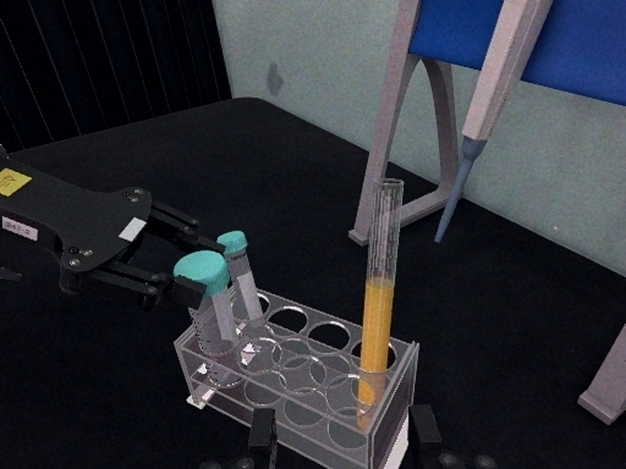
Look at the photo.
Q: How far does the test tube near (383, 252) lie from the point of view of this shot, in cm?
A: roughly 28.3 cm
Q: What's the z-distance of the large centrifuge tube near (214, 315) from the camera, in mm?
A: roughly 300 mm
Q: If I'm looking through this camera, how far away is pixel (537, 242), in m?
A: roughly 0.516 m
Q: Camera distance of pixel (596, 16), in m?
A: roughly 0.305 m
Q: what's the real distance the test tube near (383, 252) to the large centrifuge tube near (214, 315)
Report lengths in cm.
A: roughly 11.7 cm
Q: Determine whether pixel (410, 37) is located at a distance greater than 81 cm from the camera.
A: no
